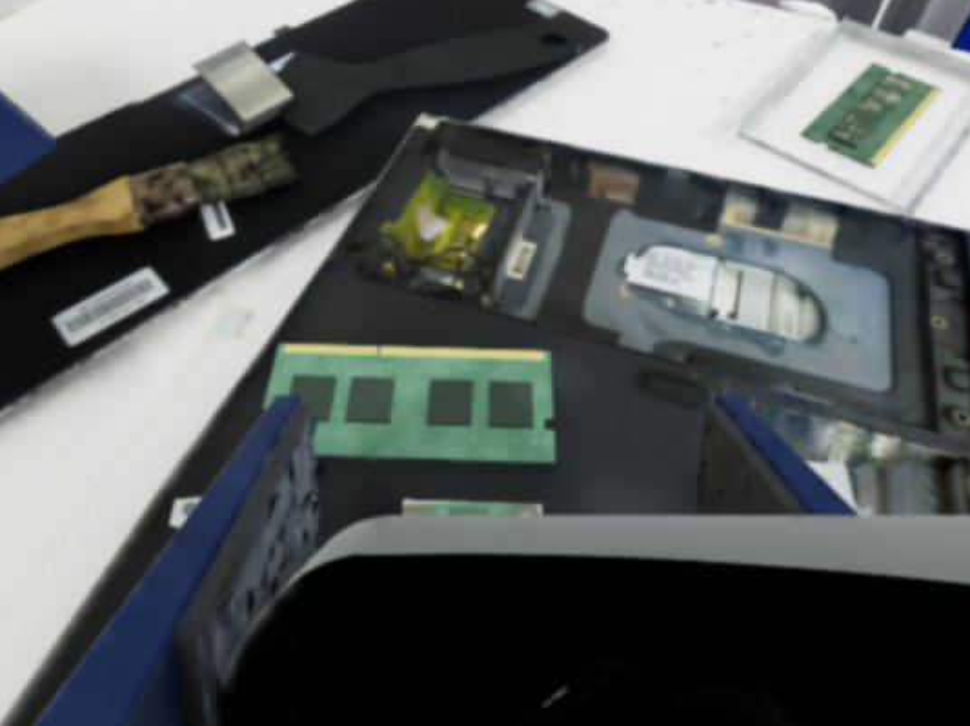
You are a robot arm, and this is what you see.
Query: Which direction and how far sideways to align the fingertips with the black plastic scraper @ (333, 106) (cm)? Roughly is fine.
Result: left: 6 centimeters
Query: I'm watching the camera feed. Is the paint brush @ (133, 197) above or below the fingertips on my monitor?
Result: above
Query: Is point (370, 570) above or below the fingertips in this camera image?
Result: below
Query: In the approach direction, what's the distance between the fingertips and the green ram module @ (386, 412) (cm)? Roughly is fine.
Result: about 4 centimeters
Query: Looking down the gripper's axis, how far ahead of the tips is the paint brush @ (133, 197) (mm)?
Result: about 138 millimeters
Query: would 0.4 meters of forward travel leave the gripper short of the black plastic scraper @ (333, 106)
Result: no
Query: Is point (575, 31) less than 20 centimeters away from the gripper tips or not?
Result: no
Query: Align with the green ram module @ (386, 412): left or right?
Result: left
